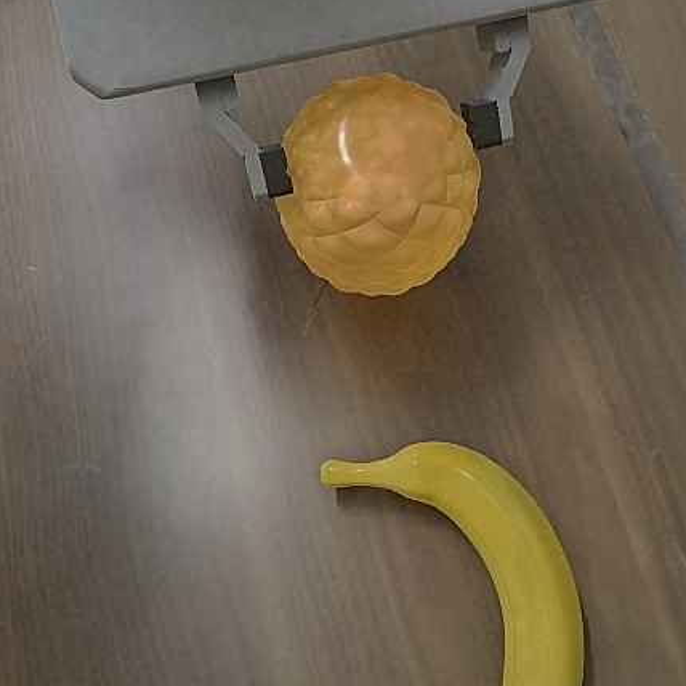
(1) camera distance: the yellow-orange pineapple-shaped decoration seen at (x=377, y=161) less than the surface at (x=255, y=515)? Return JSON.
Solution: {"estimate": true}
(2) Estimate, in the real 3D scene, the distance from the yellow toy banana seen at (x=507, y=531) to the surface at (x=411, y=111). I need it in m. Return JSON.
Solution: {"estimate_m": 0.183}
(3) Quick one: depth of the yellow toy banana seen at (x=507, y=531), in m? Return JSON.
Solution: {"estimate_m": 0.376}
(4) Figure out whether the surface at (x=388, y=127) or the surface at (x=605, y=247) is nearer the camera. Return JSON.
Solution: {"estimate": "surface at (x=388, y=127)"}
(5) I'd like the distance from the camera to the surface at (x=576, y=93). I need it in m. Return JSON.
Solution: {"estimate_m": 0.486}
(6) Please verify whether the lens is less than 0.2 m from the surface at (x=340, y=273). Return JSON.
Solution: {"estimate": false}
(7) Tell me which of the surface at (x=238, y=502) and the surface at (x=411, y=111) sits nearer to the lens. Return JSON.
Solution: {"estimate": "surface at (x=411, y=111)"}
